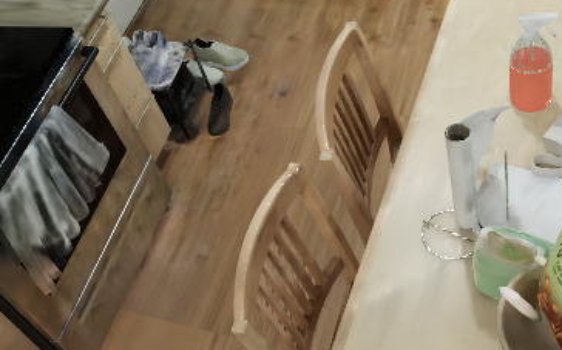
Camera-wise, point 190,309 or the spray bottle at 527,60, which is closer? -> The spray bottle at 527,60
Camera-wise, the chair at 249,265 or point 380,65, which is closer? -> The chair at 249,265
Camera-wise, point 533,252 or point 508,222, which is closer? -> Point 533,252
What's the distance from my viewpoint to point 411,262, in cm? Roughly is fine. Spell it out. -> One hundred fifty-four centimetres
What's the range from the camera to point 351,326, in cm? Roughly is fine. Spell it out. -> One hundred forty-eight centimetres
